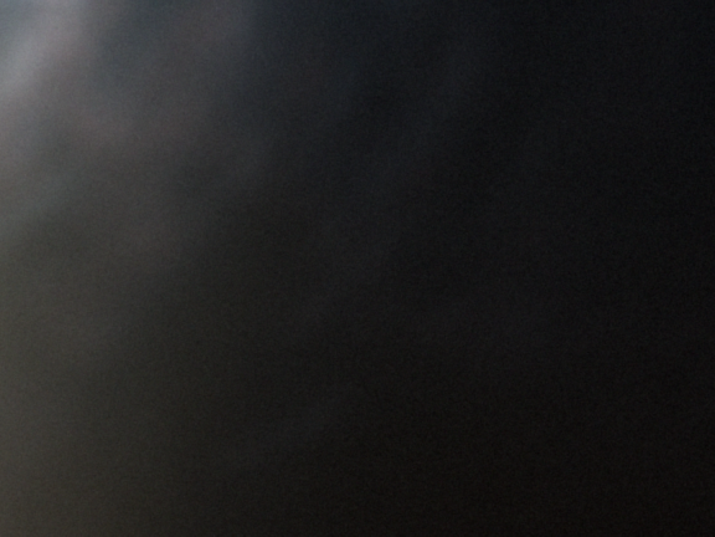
Checking the surface at (37,450) against the surface at (706,383), the one with less depth is the surface at (706,383).
The depth of the surface at (489,484) is 900 millimeters.
The distance from the camera to the surface at (302,5) is 1232 millimeters.
Behind the surface at (586,388), at a greater camera distance, sits the surface at (248,151), by 462 millimeters.
distance from the surface at (489,484) to the surface at (706,383) is roughly 261 millimeters
A string stretched from the surface at (37,450) to the surface at (248,151) would measure 814 millimeters.
Measured from the camera, the surface at (701,475) is 736 millimeters away.
